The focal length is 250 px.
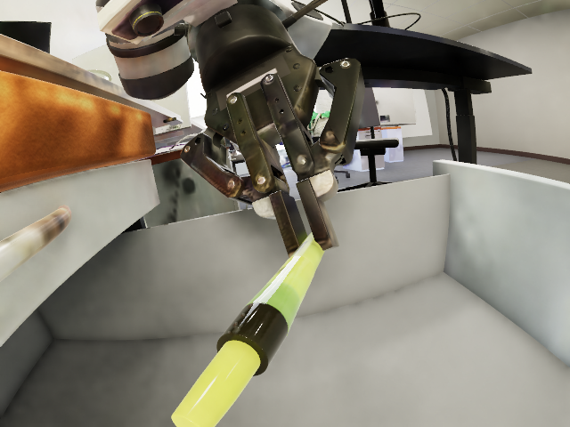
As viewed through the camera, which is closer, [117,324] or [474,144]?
[117,324]

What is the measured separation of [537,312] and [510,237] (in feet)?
0.225

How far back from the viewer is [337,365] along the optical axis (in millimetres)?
161

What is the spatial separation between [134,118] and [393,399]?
258 millimetres

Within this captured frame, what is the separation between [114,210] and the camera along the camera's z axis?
0.405 ft

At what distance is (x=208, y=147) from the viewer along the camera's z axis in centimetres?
15.5

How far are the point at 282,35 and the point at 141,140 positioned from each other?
123mm

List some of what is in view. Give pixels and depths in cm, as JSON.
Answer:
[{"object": "yellow highlighter pen", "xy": [309, 250], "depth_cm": 10.5}]

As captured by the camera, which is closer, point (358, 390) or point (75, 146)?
point (75, 146)

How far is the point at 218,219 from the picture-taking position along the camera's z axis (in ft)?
0.615

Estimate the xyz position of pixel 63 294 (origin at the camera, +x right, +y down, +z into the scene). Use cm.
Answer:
(-22.9, 8.4, 17.9)

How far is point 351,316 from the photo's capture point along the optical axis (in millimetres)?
213

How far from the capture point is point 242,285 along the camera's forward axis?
8.08 inches

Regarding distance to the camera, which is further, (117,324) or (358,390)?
(117,324)

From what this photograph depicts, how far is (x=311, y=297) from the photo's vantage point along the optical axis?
8.65 inches

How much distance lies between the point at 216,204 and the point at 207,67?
110.0 centimetres

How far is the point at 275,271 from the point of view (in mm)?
207

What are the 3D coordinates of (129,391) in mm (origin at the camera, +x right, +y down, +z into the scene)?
(-126, 145, 140)
